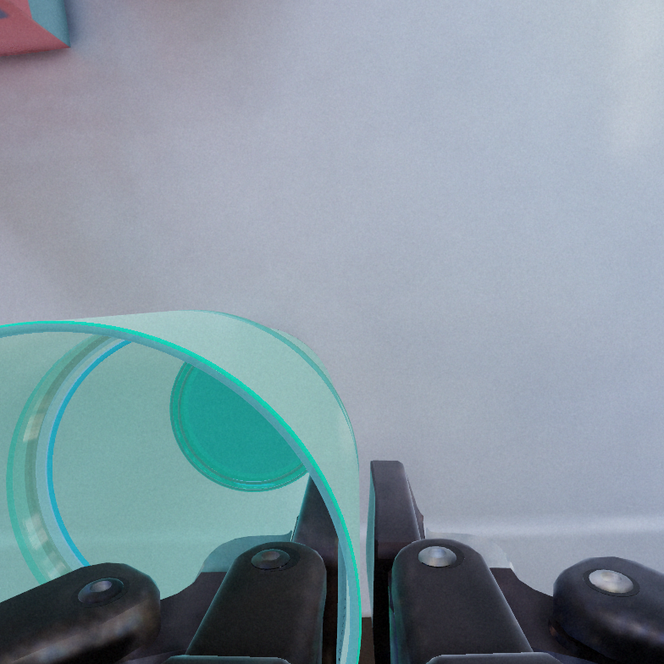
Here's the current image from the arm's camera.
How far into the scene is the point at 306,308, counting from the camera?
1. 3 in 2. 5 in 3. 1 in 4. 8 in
4

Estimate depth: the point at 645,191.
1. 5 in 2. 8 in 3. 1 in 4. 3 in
2

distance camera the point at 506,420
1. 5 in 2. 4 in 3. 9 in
3

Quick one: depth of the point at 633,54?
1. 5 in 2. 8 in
2

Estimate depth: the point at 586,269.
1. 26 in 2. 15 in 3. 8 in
3

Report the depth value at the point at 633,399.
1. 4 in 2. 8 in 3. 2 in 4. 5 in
2

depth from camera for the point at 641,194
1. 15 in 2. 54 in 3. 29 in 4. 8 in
4

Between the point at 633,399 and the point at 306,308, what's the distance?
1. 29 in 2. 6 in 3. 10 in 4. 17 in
2

